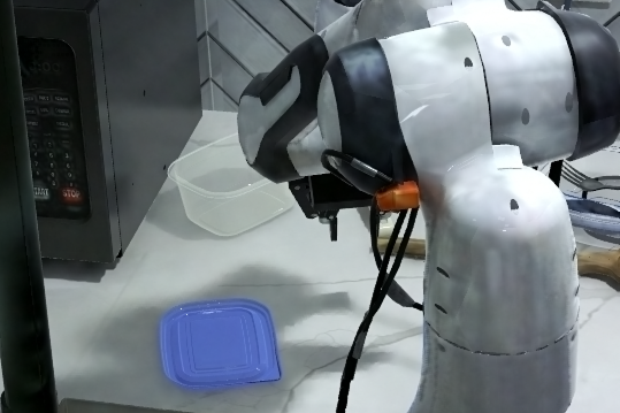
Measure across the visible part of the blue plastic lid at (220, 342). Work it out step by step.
Real size ≈ 12.1 cm
Edge pixels: (160, 351), (275, 335)
Size in pixels = √((275 - 160)² + (351 - 335)²) = 116 px
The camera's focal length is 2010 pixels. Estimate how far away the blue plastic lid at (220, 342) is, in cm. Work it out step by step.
Depth = focal length × real size / size in pixels = 2010 × 12.1 / 116 = 209.7 cm
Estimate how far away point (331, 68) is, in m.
1.388
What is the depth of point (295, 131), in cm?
168.7
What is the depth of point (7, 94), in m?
1.146
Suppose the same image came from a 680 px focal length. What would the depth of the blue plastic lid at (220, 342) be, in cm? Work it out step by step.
Depth = focal length × real size / size in pixels = 680 × 12.1 / 116 = 70.9 cm
